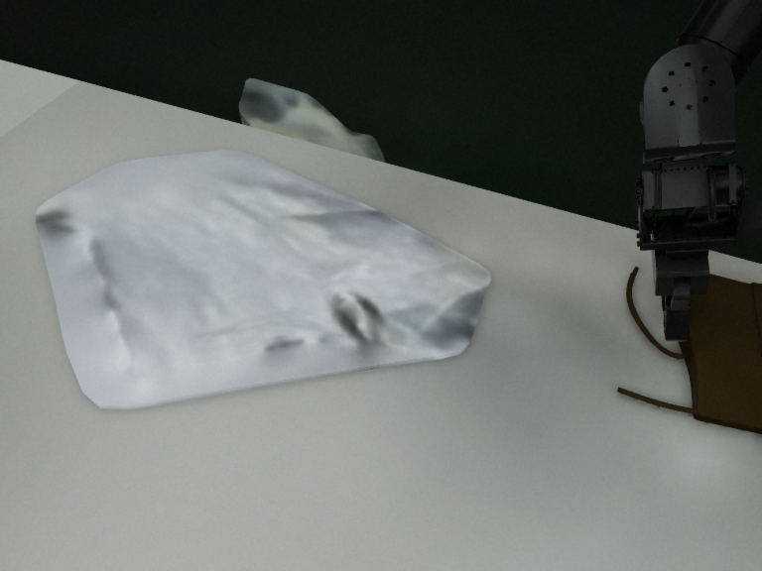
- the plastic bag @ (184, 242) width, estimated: 59 cm
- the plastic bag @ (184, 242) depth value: 102 cm
